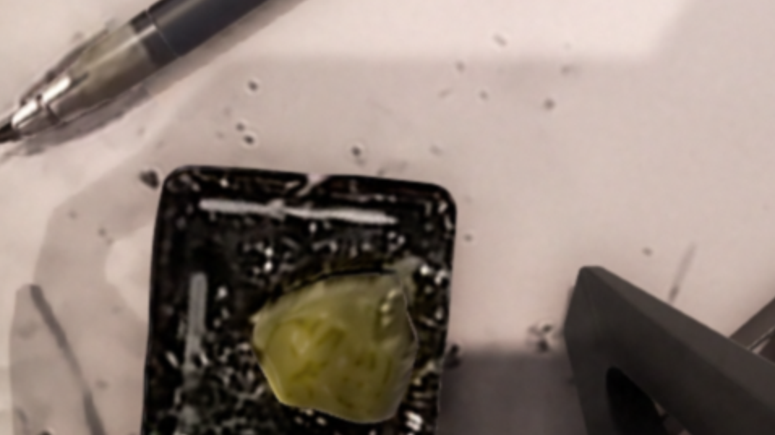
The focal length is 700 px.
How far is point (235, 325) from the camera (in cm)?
11.6
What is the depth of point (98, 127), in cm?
11.7
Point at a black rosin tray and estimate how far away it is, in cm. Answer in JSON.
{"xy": [269, 314], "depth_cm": 11.1}
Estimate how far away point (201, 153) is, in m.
0.118
